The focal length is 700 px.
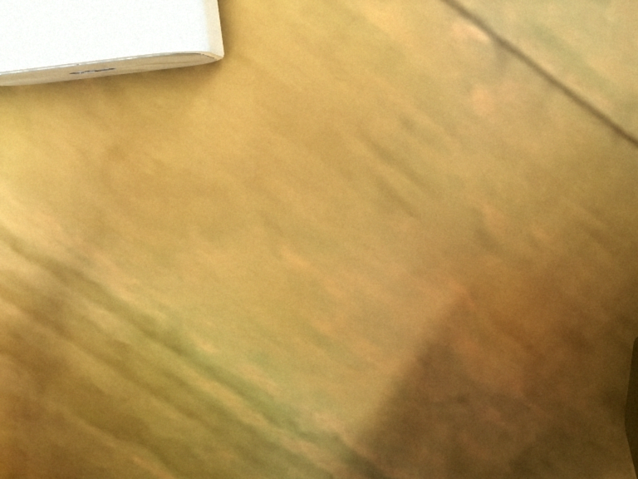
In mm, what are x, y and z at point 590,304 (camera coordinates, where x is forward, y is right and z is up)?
(132, 51, -12)

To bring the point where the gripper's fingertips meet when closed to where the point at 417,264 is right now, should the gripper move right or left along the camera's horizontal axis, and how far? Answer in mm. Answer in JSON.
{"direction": "right", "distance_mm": 21}

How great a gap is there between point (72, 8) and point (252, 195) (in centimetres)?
4.6

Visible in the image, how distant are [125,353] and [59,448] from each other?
0.026 m

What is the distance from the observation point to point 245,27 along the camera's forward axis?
0.127m

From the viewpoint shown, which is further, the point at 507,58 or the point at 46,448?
the point at 46,448

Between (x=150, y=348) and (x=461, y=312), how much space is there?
6.2cm

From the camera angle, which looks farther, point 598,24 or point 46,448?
point 46,448

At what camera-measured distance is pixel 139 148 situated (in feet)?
0.436

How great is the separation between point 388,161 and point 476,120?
0.018 m

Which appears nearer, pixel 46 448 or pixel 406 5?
pixel 406 5

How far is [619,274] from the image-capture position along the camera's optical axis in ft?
0.430

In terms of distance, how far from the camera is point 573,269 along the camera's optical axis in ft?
0.431

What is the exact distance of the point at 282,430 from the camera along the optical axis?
0.141 metres

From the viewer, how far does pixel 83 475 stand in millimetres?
146

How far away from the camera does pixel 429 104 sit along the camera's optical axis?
0.419 ft

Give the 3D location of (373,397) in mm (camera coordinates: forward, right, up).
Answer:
(139, 11, -31)

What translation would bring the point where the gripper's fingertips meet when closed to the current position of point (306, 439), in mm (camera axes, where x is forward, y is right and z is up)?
(61, -1, -24)

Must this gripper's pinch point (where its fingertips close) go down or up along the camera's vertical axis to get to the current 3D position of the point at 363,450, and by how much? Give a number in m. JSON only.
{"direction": "down", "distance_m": 0.026}

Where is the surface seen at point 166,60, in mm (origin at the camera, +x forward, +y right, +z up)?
(113, -25, 29)

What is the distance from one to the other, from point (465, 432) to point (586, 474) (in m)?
0.025

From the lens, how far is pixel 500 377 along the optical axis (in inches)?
5.36

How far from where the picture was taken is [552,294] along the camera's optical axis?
133 millimetres

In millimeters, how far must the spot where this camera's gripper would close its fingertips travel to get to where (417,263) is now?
58

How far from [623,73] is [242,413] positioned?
0.096 m
